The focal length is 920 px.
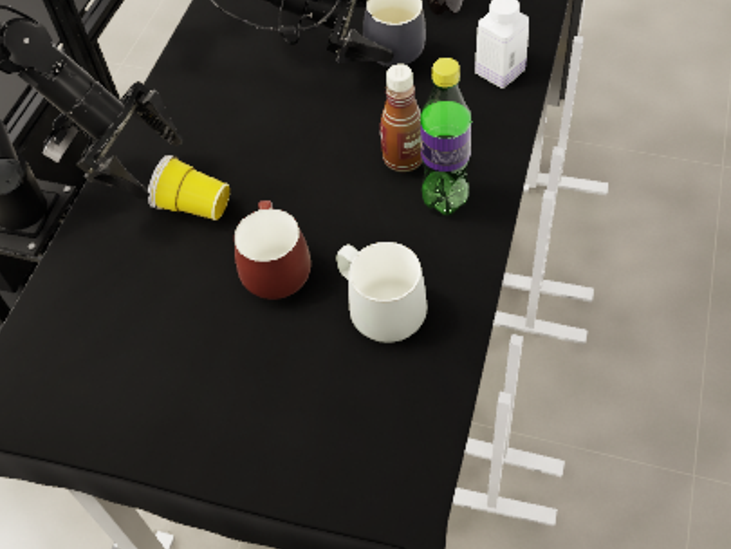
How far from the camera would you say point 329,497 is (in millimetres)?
1016

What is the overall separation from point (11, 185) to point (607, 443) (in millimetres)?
1210

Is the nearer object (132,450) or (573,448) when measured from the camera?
(132,450)

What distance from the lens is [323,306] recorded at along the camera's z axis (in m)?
1.154

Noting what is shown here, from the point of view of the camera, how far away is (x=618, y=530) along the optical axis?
5.661 feet

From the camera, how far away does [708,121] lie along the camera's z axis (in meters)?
2.272

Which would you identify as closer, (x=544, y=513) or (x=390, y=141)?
(x=390, y=141)

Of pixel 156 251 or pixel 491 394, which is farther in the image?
pixel 491 394

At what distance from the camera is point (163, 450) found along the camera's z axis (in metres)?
1.060

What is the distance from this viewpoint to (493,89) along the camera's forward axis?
4.416ft

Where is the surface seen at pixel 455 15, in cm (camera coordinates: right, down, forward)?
(14.3, -41.0, 144.3)

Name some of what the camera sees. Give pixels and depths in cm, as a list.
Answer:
- green soda bottle [441,109]: 106.4 cm
- red mug [268,246]: 119.8 cm
- yellow paper cup [192,190]: 120.4 cm
- gray cup [407,33]: 129.4 cm
- white mug [385,279]: 115.7 cm
- white container [500,58]: 130.0 cm

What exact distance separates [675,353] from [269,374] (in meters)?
1.116

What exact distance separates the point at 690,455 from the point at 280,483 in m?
1.061

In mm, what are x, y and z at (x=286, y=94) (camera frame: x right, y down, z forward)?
(-119, -268, 1368)

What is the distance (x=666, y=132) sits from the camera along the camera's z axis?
2.261 metres

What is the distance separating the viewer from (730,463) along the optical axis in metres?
1.782

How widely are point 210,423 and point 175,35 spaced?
685 mm
